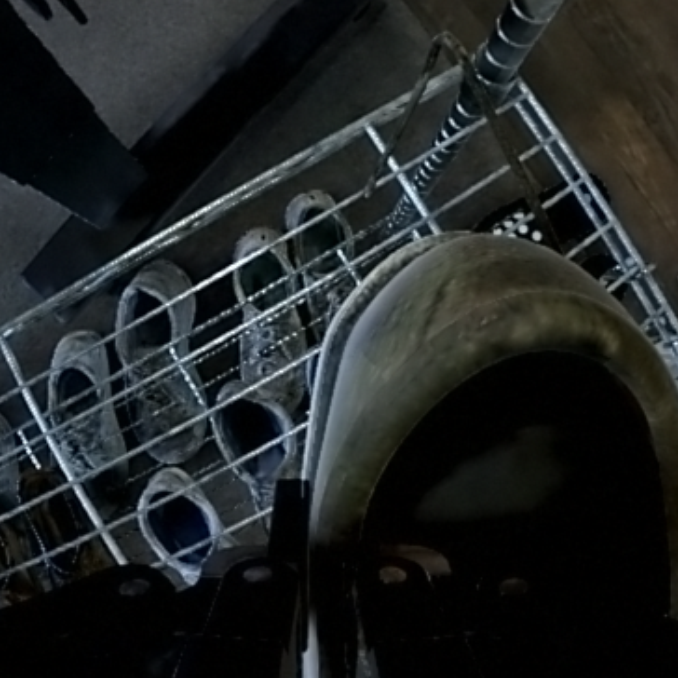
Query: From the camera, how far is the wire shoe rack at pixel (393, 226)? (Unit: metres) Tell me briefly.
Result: Estimated at 0.755 meters.
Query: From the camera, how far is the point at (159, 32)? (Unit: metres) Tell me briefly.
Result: Estimated at 0.887 meters.
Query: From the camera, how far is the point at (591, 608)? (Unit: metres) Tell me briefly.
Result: Estimated at 0.083 meters.
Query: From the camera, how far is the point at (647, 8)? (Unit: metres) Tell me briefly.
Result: Estimated at 0.931 meters.
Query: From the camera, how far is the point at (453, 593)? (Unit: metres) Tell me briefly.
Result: Estimated at 0.099 meters.
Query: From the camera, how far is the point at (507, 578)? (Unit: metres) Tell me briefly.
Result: Estimated at 0.093 meters.
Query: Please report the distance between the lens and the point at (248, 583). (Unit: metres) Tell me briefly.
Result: Roughly 0.093 meters from the viewpoint.
